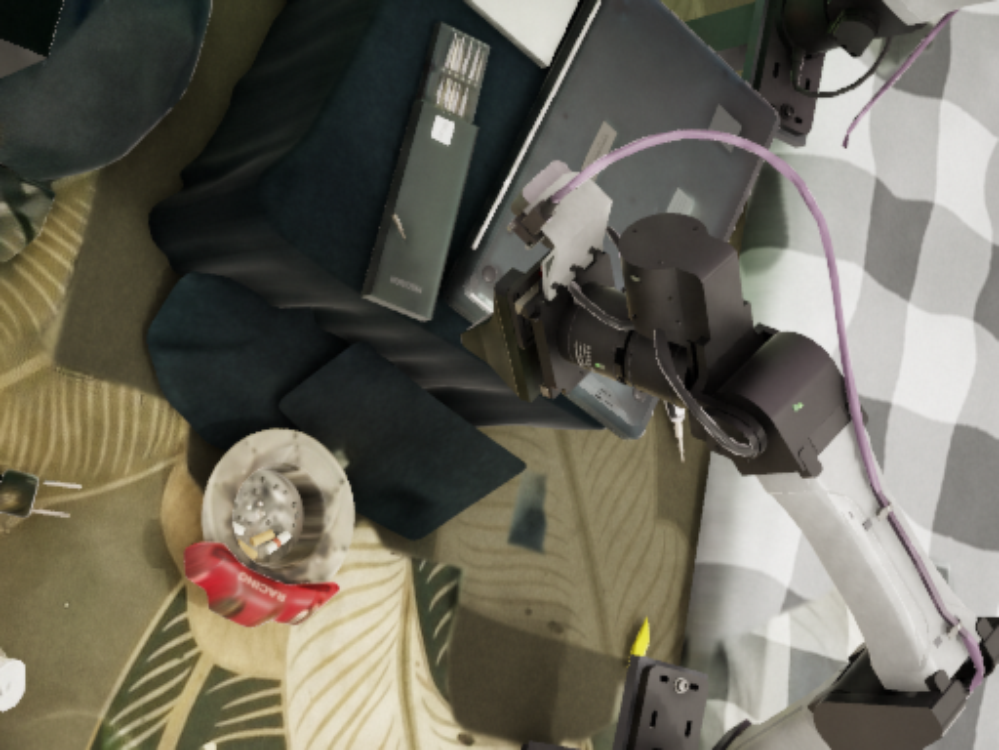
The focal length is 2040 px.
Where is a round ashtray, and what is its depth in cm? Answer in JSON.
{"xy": [319, 485], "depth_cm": 167.3}
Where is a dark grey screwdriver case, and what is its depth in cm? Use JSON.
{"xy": [445, 145], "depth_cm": 156.3}
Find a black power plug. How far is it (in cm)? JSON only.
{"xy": [18, 491], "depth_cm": 152.8}
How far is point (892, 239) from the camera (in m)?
2.062
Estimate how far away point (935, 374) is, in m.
2.086
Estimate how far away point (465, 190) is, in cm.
159.0
